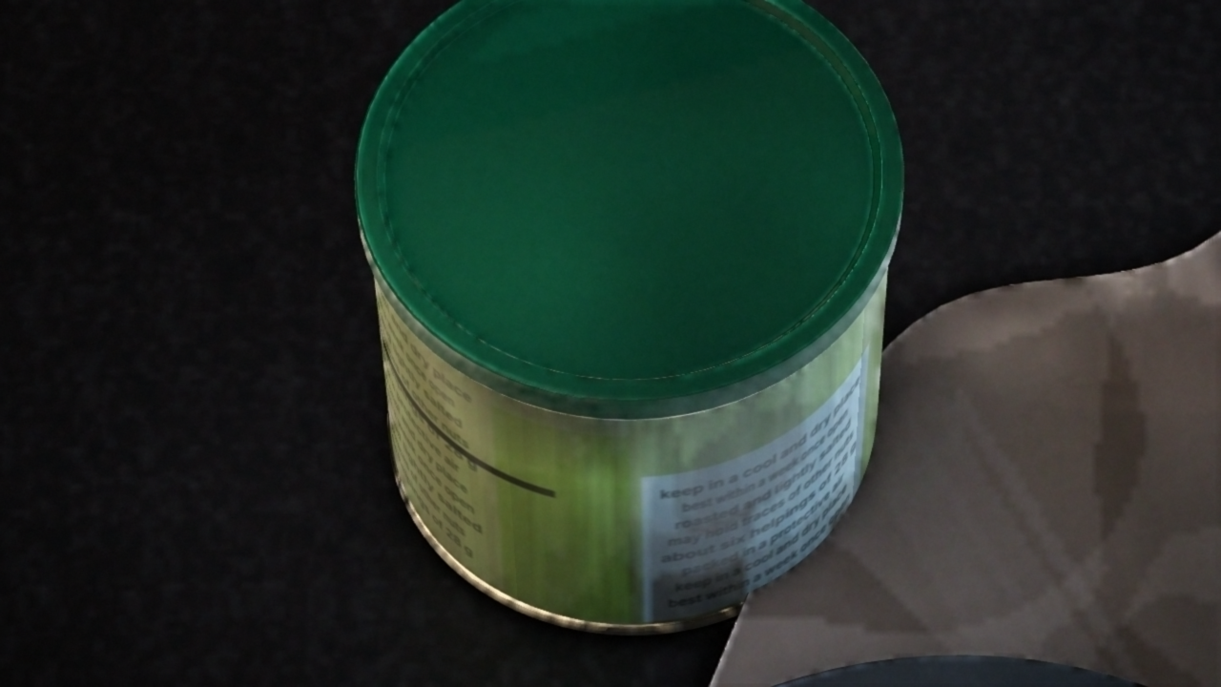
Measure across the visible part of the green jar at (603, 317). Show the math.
Physical size ≈ 8.0 cm
Edges: (378, 317), (884, 317)
Apparent size = 884 − 378 = 506 px
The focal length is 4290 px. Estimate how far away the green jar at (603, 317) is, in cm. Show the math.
Depth = focal length × physical size / apparent size = 4290 × 8.0 / 506 = 67.8 cm
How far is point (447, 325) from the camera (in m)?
0.656
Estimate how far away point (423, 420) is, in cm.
68.9
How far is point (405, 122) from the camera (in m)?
0.679
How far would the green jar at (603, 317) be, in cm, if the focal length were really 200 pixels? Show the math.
Depth = focal length × physical size / apparent size = 200 × 8.0 / 506 = 3.2 cm
